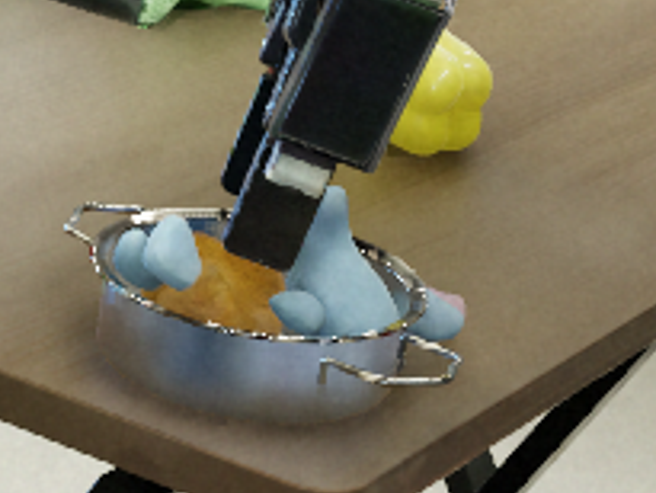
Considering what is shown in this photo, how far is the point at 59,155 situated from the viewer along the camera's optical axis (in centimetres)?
109.4

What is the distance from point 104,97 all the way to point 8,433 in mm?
1445

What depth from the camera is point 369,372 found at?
89.1 centimetres

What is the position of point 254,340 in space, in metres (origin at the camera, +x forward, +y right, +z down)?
(0.894, -0.021, 0.026)

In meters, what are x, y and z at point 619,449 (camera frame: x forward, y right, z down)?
(2.756, 0.250, 0.175)

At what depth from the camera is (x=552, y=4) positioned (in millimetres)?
1372

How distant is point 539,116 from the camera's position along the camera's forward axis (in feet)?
4.005

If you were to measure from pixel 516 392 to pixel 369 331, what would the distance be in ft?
0.197

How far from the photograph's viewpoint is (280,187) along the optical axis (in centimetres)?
90.2

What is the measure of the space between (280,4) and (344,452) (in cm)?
14.4

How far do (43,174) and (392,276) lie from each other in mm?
167

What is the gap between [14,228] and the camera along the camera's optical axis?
3.351ft

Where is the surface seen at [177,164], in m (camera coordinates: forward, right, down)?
(1.104, -0.052, -0.028)

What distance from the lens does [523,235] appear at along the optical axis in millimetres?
1093

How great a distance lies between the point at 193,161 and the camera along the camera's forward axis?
111.0cm

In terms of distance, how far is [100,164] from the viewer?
109.1cm
